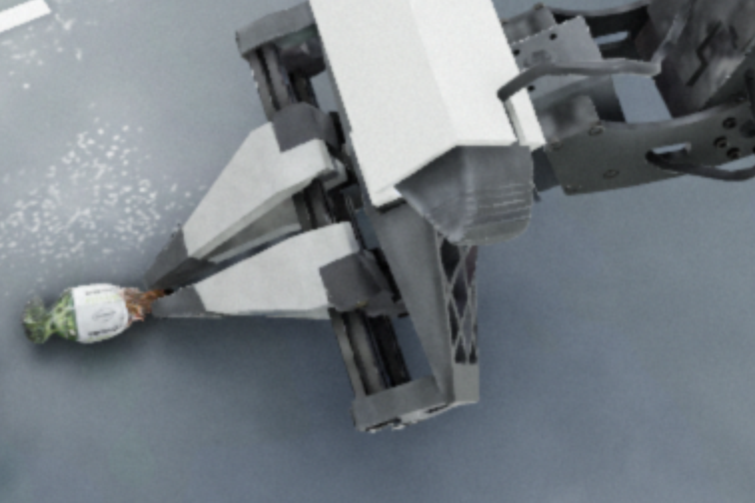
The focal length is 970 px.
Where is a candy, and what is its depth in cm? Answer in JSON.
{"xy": [78, 318], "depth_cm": 35.4}
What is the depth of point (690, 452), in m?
0.392
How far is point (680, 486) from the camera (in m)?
0.387
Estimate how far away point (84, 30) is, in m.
0.421
